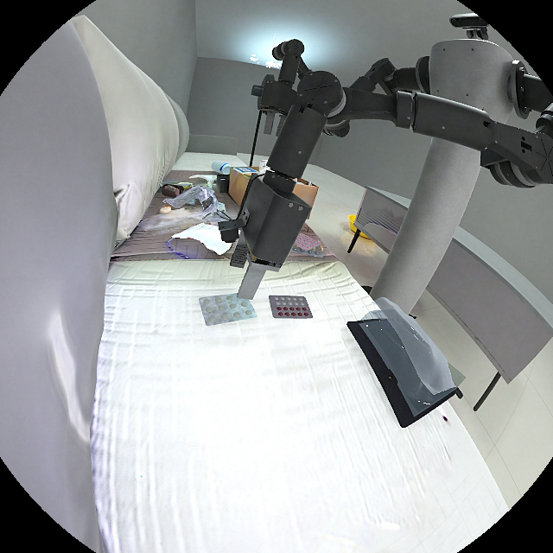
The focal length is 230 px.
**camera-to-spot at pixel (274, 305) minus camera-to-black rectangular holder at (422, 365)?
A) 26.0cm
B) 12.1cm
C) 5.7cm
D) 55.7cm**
B

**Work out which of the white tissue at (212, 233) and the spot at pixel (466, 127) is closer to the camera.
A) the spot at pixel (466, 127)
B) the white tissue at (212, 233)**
A

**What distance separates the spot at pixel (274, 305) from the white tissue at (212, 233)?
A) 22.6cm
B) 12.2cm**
A

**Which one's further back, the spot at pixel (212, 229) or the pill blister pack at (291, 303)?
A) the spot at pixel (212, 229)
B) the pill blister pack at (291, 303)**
A

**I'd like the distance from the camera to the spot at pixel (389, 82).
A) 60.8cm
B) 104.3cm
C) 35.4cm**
A

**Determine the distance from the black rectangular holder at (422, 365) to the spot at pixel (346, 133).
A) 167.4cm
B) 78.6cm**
B

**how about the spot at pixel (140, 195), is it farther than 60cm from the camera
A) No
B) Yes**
A

